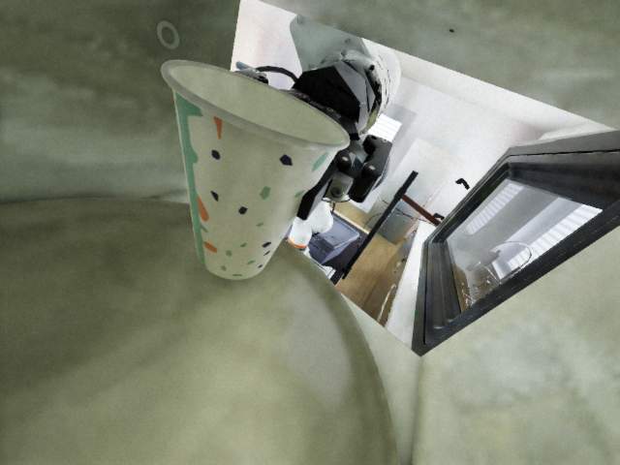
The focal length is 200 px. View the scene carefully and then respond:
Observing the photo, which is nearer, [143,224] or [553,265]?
[553,265]

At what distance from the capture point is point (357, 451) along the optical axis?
113 mm

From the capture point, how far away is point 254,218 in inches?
4.02

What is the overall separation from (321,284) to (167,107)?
0.736ft

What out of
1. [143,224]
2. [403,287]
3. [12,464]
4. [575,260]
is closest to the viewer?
[12,464]

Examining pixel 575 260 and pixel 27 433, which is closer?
pixel 27 433

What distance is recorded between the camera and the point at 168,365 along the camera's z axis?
0.110m

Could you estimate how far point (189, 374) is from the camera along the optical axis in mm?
110

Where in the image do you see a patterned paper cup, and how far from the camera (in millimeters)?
(231, 153), 77 millimeters

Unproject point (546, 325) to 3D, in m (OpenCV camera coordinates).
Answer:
(0.129, 0.051, 0.109)

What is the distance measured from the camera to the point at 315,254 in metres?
1.284

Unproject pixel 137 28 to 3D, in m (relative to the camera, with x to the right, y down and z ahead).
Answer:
(-0.122, -0.144, 0.141)

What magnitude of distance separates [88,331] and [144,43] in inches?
7.77

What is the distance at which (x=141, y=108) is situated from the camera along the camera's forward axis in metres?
0.177

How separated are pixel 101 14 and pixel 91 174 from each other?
114mm

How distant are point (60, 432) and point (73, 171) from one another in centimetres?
18.0

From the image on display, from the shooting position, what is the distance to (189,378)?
10.9cm

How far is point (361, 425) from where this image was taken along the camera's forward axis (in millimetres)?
123
